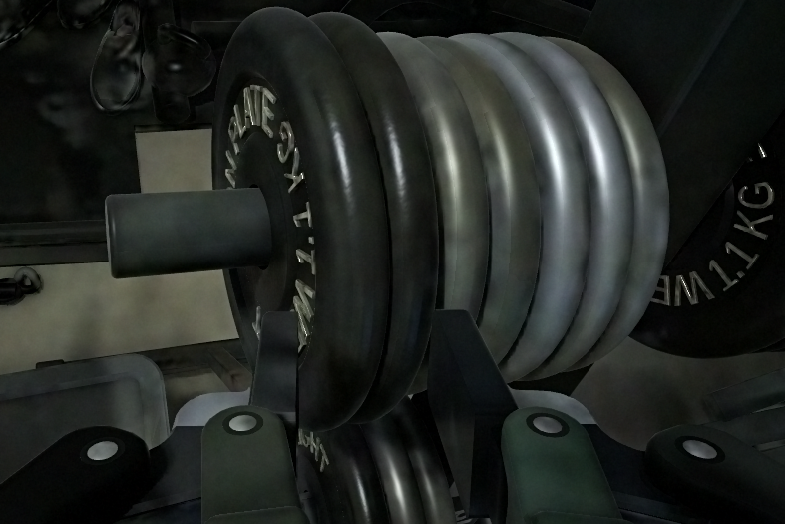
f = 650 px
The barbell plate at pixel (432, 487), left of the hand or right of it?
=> right
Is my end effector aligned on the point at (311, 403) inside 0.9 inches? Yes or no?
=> No
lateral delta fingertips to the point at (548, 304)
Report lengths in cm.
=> right: 5.6
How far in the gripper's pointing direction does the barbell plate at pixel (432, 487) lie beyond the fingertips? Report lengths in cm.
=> 14.6
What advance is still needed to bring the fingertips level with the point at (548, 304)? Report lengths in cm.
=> 4.3
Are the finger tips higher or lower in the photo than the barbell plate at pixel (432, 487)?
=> Higher
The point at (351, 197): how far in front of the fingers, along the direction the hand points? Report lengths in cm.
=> 2.0
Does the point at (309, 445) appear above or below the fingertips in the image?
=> Below
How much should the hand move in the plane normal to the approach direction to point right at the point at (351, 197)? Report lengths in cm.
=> left: 0.2, up: 2.9
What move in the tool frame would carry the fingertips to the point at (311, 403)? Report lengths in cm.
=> left: 1.1, down: 3.4, forward: 3.2
